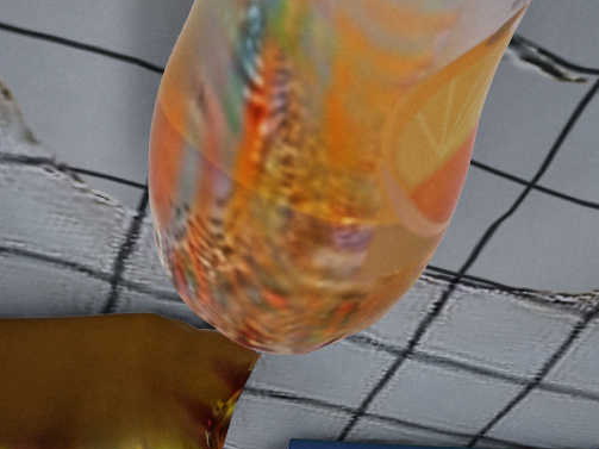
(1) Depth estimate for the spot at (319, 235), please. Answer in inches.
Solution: 6.0
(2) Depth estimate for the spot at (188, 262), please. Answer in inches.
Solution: 6.7
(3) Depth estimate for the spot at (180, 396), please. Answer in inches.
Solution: 9.3
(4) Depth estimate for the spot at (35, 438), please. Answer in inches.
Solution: 8.5
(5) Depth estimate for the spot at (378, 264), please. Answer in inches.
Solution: 6.3
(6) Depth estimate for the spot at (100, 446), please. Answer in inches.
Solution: 8.5
